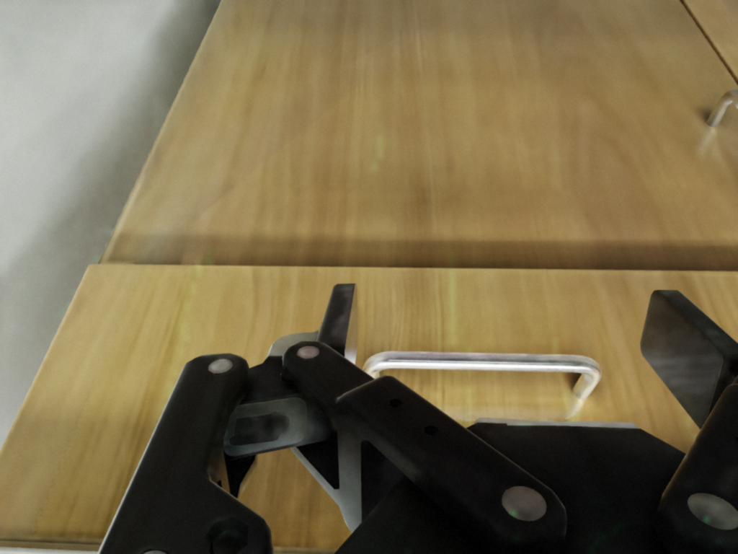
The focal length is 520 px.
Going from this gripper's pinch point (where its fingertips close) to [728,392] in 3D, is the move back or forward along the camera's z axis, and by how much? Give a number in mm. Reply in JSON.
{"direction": "back", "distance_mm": 76}

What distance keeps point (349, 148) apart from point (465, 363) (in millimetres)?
212

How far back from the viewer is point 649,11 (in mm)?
489

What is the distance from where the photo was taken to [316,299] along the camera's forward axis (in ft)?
0.955

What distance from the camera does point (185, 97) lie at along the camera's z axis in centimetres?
43.3

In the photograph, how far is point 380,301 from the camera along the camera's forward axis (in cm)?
28.9

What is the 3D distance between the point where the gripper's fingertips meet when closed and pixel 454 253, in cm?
14.9

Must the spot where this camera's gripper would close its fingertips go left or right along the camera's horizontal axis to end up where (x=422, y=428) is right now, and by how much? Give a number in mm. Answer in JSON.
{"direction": "left", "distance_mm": 31}

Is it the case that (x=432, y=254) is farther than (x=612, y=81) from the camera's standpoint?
No

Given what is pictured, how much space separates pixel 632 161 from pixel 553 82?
0.344 feet

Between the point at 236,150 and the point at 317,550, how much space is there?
0.281 metres

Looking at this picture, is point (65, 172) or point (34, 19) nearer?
point (34, 19)

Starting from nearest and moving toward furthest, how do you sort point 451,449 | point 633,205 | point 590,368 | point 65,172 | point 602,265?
point 451,449 < point 590,368 < point 602,265 < point 633,205 < point 65,172

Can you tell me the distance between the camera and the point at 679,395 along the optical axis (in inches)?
5.35

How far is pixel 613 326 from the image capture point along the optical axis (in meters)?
0.273

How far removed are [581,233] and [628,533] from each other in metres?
0.273

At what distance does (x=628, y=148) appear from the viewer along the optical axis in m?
0.370

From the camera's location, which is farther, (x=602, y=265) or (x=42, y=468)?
(x=602, y=265)

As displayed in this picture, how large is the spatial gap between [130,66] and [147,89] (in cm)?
3.5

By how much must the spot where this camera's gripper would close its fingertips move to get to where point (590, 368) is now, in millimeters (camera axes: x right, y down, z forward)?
(57, 34, 57)

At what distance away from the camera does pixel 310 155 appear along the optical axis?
380mm

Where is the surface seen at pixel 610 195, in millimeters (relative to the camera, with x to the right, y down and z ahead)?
(159, -54, 342)

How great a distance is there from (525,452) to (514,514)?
0.022 metres

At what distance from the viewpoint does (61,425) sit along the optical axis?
9.90 inches

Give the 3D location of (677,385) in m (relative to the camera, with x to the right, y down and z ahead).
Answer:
(0.081, 0.029, 0.137)

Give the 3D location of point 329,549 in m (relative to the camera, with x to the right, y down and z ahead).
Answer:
(-0.016, 0.112, 0.214)

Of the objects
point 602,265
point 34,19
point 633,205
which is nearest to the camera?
point 602,265
